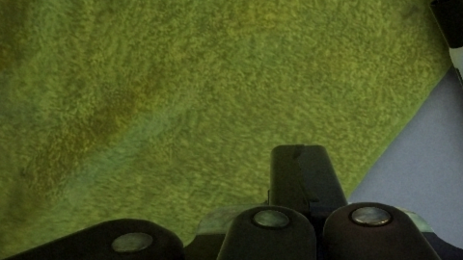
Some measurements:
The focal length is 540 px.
Distance from the fingertips to the spot at <16, 189>: 9 inches.
The gripper's remaining advance to be level with the spot at <439, 42> is 6 inches.
The end effector points straight at the spot at <439, 42> after shifting 3 inches to the right and 1 inch up.
